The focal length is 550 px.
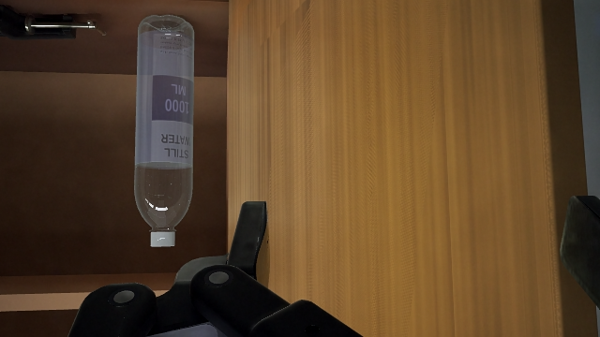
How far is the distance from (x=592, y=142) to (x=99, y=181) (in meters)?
0.925

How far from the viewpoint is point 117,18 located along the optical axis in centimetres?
71.3

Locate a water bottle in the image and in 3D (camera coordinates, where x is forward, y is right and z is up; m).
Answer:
(155,181), at (0.666, -0.175, -0.015)

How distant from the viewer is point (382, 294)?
0.309 metres

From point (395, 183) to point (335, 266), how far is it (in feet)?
0.298

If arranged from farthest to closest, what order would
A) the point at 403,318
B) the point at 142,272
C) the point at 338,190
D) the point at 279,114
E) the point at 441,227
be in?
the point at 142,272, the point at 279,114, the point at 338,190, the point at 403,318, the point at 441,227

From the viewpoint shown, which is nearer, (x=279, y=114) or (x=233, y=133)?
(x=279, y=114)

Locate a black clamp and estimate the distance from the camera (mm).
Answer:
[66, 30], 687 mm

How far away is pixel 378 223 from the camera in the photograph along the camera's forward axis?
0.315m

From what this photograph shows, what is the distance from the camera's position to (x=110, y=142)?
94.2 centimetres

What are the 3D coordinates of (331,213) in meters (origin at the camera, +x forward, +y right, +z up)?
(0.373, 0.021, -0.031)

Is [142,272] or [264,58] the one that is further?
[142,272]

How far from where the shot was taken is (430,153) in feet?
0.890

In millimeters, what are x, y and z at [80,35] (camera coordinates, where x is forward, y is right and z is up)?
(771, -307, 186)

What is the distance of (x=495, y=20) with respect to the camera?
23.2 cm

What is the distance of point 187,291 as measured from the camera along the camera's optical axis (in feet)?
0.393

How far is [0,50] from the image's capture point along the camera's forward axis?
82.8 cm

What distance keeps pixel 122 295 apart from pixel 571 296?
162 mm

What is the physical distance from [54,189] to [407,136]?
2.573 ft
